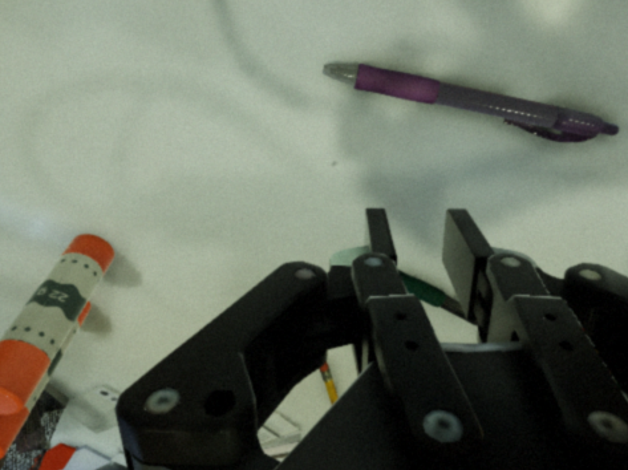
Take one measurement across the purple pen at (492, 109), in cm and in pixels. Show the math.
Physical size ≈ 14.0 cm
Endpoints: (322, 73), (612, 135)
Size in the image = √((612 − 322)² + (135 − 73)²) = 297 px
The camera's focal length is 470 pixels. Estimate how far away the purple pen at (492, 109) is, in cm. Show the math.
Distance = focal length × physical size ÷ size in the image = 470 × 14.0 ÷ 297 = 22.2 cm
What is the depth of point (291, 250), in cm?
29.1
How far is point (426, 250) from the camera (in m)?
0.285
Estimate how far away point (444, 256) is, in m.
0.170
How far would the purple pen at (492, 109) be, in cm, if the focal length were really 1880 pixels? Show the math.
Distance = focal length × physical size ÷ size in the image = 1880 × 14.0 ÷ 297 = 88.6 cm
